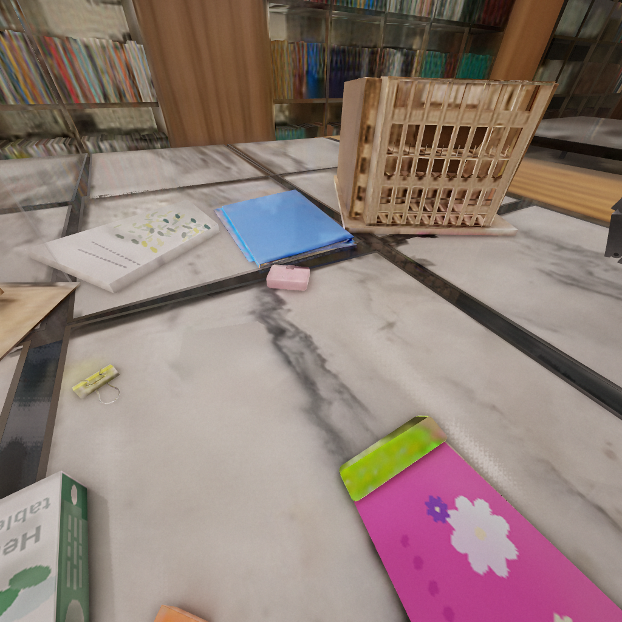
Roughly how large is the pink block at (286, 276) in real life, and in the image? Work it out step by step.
Physical size: about 7.0 cm
Opposite edges: (267, 275), (309, 278)
Apparent size = sqrt((309 - 267)^2 + (278 - 275)^2) = 42 px
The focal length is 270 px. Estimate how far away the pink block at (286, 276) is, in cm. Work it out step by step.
Distance from the camera = focal length * physical size / apparent size = 270 * 7.0 / 42 = 45.0 cm
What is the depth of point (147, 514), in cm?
22.3
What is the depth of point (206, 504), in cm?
22.9
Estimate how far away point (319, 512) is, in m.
0.226
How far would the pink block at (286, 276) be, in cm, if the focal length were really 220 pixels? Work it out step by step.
Distance from the camera = focal length * physical size / apparent size = 220 * 7.0 / 42 = 36.7 cm
